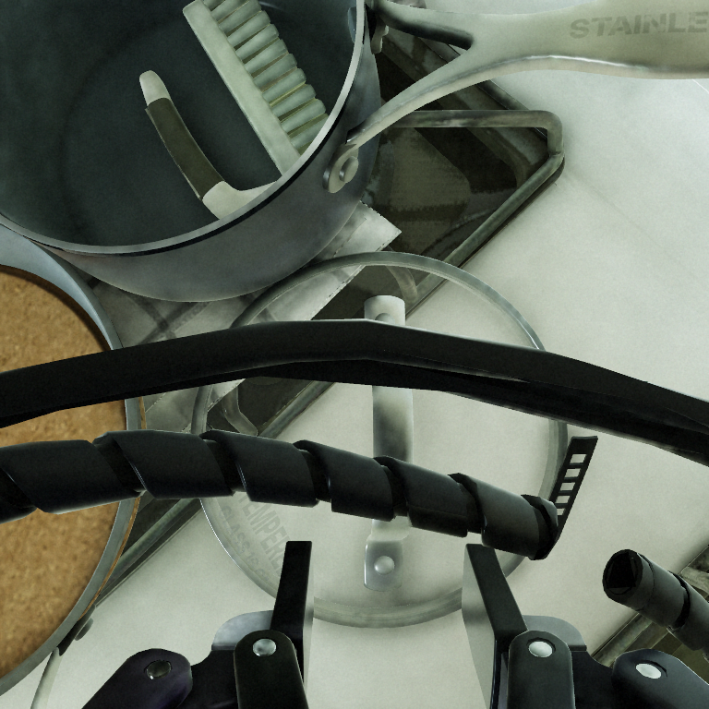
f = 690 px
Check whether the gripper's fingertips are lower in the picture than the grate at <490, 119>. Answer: Yes.
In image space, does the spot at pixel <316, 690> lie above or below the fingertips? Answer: The spot at pixel <316, 690> appears below the fingertips in the 2D image.
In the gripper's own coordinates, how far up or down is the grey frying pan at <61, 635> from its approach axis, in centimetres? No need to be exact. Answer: The gripper should go 6 cm down.
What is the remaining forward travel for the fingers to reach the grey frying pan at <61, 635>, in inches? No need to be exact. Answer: The grey frying pan at <61, 635>: 2 in.
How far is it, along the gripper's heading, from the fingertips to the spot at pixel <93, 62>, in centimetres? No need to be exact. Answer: 20 cm more.
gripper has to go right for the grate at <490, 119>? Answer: Yes.
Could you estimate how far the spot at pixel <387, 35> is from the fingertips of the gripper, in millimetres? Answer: About 294 mm.
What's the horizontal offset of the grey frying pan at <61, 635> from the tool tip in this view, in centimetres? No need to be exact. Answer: Estimate: 11 cm left.
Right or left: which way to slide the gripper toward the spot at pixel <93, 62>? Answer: Left, I think.
